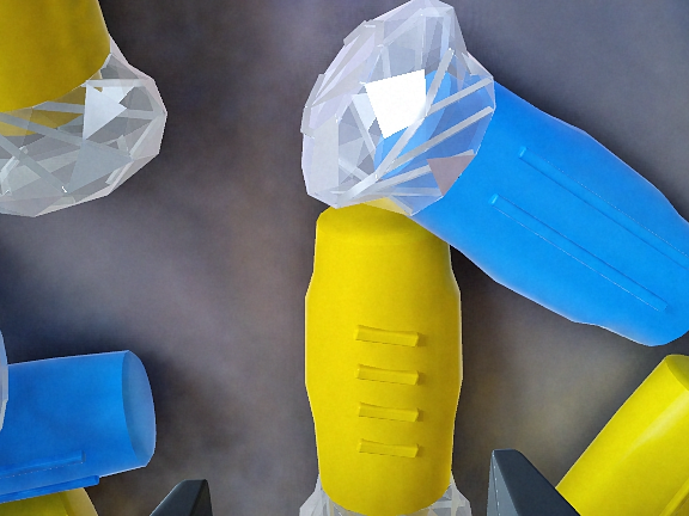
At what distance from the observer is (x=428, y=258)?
12.0cm

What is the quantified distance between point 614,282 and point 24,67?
70 mm

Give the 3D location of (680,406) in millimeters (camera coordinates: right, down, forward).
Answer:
(46, 21, 134)

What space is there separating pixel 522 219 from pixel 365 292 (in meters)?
0.02

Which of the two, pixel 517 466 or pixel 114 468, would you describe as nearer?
pixel 517 466

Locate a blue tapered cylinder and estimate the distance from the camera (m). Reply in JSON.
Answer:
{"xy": [380, 134], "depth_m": 0.100}

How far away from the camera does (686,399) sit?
13.3 cm

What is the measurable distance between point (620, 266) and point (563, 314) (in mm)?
12

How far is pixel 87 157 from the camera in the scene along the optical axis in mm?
105

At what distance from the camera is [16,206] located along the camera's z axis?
106 mm

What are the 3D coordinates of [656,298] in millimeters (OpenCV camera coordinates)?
(38, 5, 118)

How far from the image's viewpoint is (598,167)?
0.12 metres

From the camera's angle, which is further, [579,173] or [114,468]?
[114,468]

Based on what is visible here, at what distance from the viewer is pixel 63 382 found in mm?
134

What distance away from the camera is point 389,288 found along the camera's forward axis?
0.392ft

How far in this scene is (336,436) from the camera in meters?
0.13
